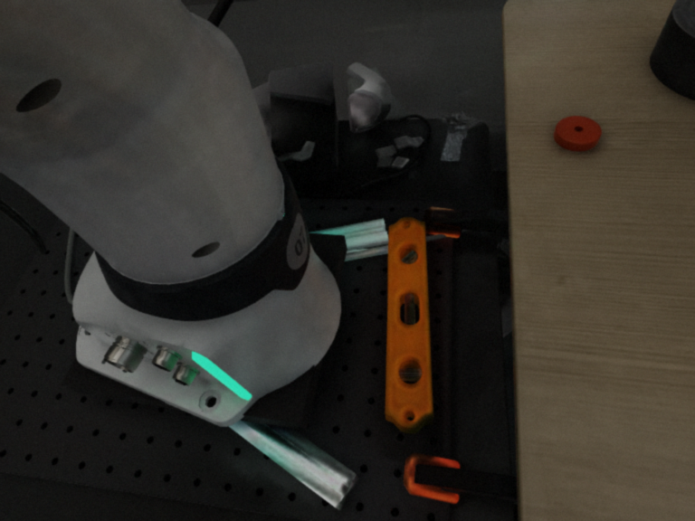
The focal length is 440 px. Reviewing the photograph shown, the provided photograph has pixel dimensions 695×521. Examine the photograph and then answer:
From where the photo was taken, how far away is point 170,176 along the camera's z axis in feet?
0.56

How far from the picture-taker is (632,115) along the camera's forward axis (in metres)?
0.40

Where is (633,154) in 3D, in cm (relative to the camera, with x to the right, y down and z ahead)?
(24.3, -9.0, 37.2)

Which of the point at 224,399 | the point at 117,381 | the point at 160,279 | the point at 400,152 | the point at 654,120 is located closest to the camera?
the point at 160,279

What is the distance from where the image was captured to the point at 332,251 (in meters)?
0.39

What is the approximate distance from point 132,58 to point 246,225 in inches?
4.02

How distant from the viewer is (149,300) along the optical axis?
23.6 cm

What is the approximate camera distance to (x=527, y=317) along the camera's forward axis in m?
0.30

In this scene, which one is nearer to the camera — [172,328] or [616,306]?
[172,328]

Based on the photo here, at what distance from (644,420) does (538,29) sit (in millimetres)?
426

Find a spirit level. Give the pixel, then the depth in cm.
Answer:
(404, 347), 35.9 cm

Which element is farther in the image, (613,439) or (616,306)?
(616,306)

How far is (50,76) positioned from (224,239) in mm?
110

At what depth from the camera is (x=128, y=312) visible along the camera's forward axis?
27.4 centimetres

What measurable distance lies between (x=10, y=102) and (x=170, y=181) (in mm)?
65

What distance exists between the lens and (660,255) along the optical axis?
0.32 meters

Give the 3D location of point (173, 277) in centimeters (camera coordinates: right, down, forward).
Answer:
(-8.7, 0.8, 22.0)

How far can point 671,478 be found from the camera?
0.24 m
